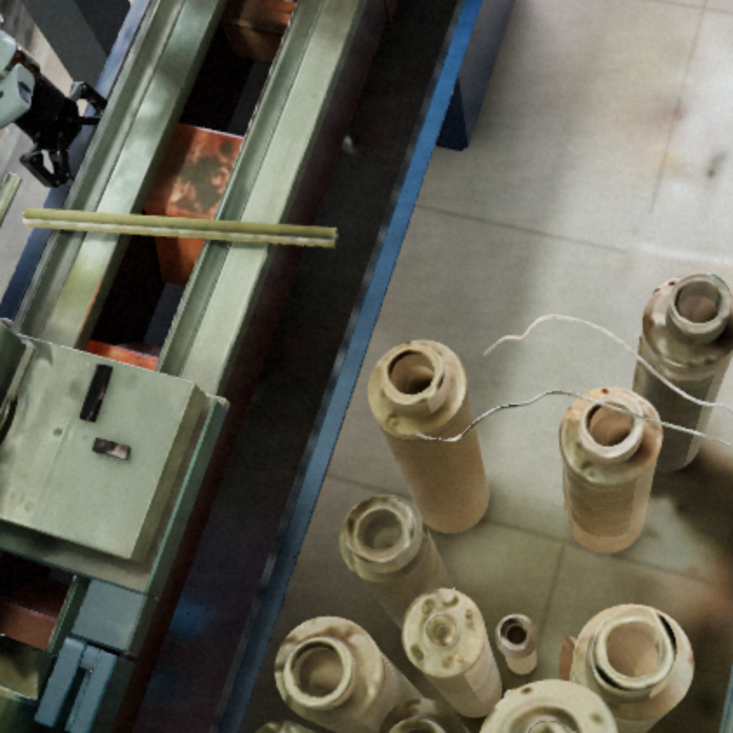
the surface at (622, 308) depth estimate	7 feet
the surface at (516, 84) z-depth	8 feet
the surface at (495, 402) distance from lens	7 feet
